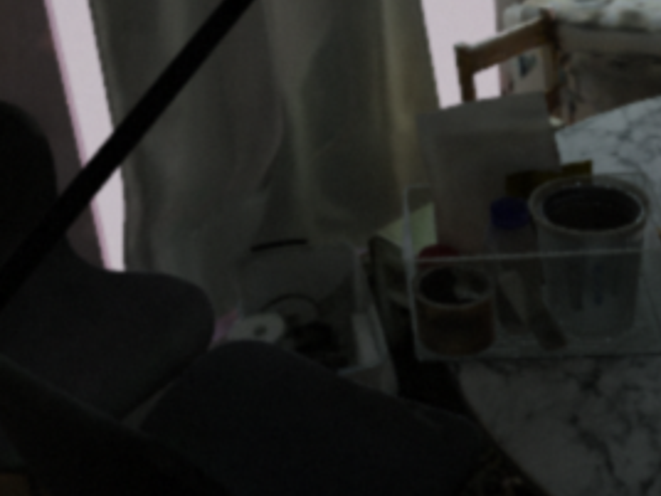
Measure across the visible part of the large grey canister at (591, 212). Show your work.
Actual size ≈ 11.2 cm
Edge pixels: (533, 216), (650, 210)
Size in pixels = √((650 − 533)² + (216 − 210)²) = 117 px
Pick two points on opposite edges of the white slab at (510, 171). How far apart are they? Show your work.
Actual size ≈ 14.0 cm
Edge pixels: (429, 187), (562, 161)
Size in pixels = √((562 − 429)² + (187 − 161)²) = 136 px
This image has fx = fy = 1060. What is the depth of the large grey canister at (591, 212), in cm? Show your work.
Depth = focal length × actual size / size in pixels = 1060 × 11.2 / 117 = 101.5 cm
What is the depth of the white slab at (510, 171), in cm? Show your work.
Depth = focal length × actual size / size in pixels = 1060 × 14.0 / 136 = 109.1 cm
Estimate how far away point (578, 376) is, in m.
1.020
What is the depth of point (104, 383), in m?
1.592
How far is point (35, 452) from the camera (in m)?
1.150
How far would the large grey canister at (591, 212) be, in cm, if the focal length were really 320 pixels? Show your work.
Depth = focal length × actual size / size in pixels = 320 × 11.2 / 117 = 30.6 cm
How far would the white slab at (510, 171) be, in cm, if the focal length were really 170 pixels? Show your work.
Depth = focal length × actual size / size in pixels = 170 × 14.0 / 136 = 17.5 cm
